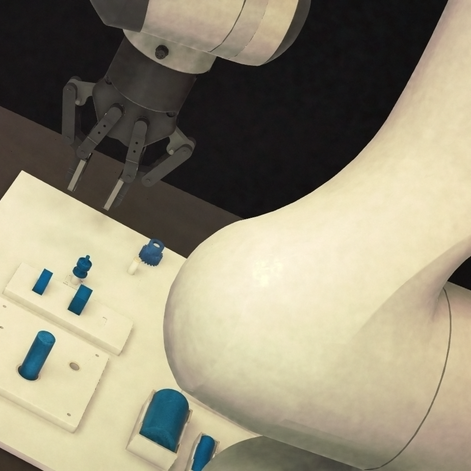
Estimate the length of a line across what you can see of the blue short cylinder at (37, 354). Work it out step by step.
Actual size ≈ 4.5 cm
Edge pixels: (25, 379), (49, 332)
Apparent size = √((49 - 25)² + (379 - 332)²) = 53 px
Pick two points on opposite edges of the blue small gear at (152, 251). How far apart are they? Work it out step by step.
Actual size ≈ 2.5 cm
Edge pixels: (146, 262), (159, 240)
Apparent size = √((159 - 146)² + (262 - 240)²) = 26 px
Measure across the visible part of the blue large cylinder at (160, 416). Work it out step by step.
Actual size ≈ 3.2 cm
Edge pixels: (146, 411), (183, 424)
Apparent size = √((183 - 146)² + (424 - 411)²) = 39 px
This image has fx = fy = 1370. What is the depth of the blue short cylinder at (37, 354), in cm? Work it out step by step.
Distance from the camera = focal length · actual size / apparent size = 1370 · 4.5 / 53 = 116.3 cm
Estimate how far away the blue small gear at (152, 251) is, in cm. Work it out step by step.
Distance from the camera = focal length · actual size / apparent size = 1370 · 2.5 / 26 = 131.7 cm
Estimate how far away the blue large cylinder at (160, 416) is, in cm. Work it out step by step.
Distance from the camera = focal length · actual size / apparent size = 1370 · 3.2 / 39 = 112.4 cm
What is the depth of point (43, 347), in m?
1.09
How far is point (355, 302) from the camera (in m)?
0.66
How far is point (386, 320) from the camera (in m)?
0.66
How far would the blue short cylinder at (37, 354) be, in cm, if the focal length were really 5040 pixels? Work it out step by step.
Distance from the camera = focal length · actual size / apparent size = 5040 · 4.5 / 53 = 427.9 cm
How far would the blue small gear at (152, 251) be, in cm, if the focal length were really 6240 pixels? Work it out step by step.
Distance from the camera = focal length · actual size / apparent size = 6240 · 2.5 / 26 = 600.0 cm
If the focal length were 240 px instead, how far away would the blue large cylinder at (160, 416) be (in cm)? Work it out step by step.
Distance from the camera = focal length · actual size / apparent size = 240 · 3.2 / 39 = 19.7 cm
